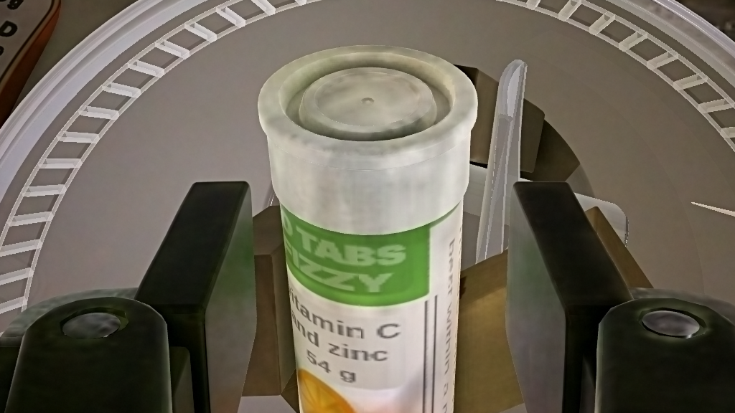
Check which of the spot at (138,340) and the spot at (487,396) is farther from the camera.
The spot at (487,396)

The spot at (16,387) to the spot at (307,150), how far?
7.2 cm

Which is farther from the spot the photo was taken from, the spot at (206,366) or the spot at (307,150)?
The spot at (307,150)

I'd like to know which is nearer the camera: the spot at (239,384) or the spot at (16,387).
The spot at (16,387)

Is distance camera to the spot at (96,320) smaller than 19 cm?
Yes

